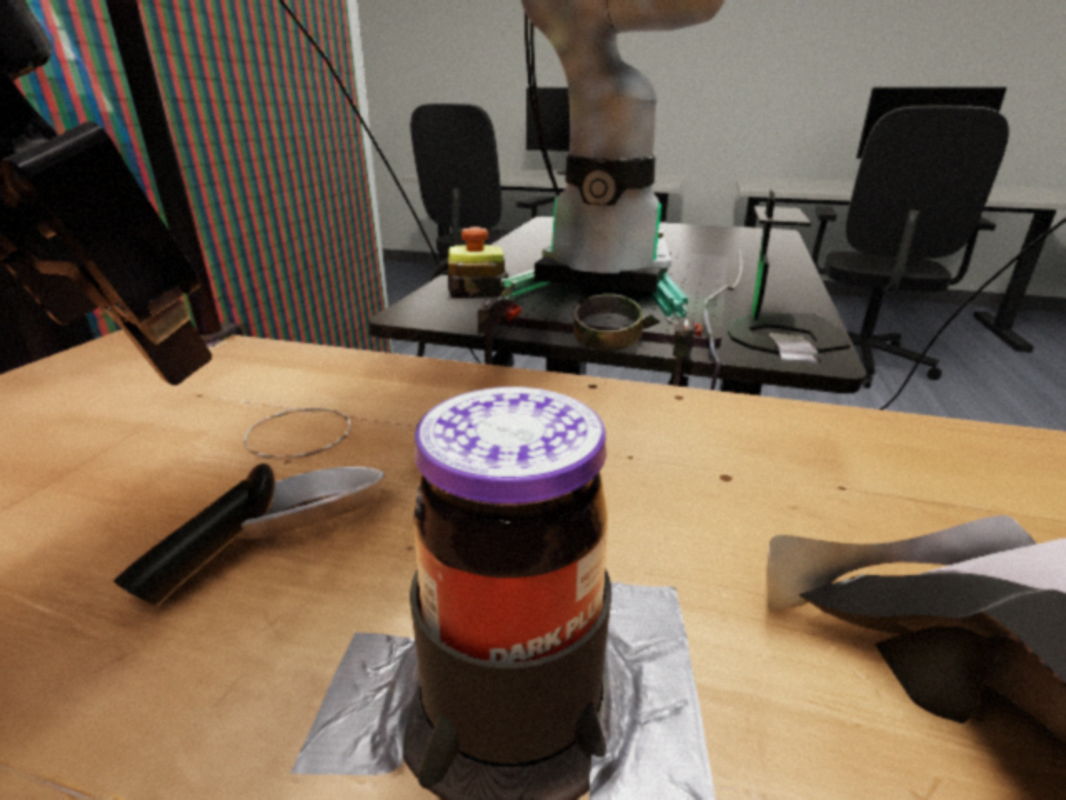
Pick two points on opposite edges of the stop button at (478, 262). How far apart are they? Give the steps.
Real size ≈ 10.3 cm
Endpoints: (478, 226), (478, 298)
Apparent size = 298 − 226 = 72 px
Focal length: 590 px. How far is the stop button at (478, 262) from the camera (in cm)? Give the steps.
Distance = focal length × real size ÷ apparent size = 590 × 10.3 ÷ 72 = 84.4 cm
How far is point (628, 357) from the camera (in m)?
0.68
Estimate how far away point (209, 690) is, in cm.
26.7
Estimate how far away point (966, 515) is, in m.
0.39
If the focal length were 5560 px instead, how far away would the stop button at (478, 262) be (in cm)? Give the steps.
Distance = focal length × real size ÷ apparent size = 5560 × 10.3 ÷ 72 = 795.4 cm
